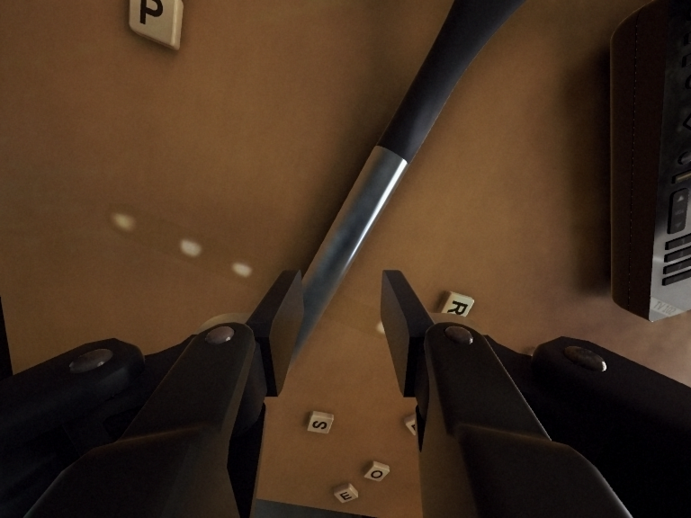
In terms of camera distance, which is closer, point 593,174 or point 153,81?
point 153,81

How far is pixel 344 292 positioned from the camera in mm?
147

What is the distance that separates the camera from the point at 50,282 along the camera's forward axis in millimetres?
138

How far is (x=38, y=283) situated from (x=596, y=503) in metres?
0.245

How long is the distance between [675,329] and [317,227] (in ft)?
0.912

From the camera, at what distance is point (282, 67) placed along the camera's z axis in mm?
106

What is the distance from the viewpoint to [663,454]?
33 mm

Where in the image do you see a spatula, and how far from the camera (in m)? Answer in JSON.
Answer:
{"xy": [398, 155], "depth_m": 0.099}

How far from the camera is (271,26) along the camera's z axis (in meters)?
0.100

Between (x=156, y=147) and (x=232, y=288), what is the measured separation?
87 mm

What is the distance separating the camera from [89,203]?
0.404 feet

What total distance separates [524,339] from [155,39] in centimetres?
27.8

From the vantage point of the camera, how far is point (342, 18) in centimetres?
10.0

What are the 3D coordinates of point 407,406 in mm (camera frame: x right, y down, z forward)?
(52, 124, 184)

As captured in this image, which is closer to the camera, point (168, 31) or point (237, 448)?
point (237, 448)

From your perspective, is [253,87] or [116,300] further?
[116,300]

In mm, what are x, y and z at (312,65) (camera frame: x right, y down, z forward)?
(-16, -93, 106)

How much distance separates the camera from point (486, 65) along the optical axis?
10.8 centimetres
